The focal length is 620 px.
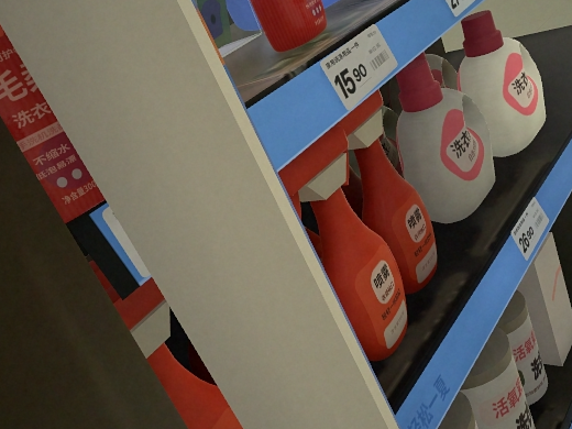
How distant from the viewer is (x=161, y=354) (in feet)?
1.30

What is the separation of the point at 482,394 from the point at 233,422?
1.183ft

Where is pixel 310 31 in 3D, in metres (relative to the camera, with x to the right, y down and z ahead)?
(0.020, -0.145, 0.493)

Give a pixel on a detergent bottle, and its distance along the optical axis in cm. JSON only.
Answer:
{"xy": [284, 15], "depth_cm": 47.8}

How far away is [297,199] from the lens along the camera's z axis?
0.49m

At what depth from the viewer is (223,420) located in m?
0.42

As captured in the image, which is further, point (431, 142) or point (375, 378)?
point (431, 142)

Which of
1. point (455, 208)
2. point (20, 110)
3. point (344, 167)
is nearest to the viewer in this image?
point (20, 110)

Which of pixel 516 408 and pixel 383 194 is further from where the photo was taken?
pixel 516 408

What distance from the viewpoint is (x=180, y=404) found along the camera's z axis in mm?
402

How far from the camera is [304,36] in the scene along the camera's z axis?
48.9 cm

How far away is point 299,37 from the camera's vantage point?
0.49m

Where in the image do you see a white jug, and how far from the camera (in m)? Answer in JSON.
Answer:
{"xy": [432, 149], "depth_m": 0.655}

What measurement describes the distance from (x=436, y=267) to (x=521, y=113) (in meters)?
0.25

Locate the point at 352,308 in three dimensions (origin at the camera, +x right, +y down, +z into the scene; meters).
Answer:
(0.055, 0.078, 0.517)

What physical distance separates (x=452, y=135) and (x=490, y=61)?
161 mm

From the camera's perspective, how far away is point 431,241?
0.63m

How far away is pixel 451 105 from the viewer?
26.05 inches

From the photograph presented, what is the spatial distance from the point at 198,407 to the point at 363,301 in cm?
17.2
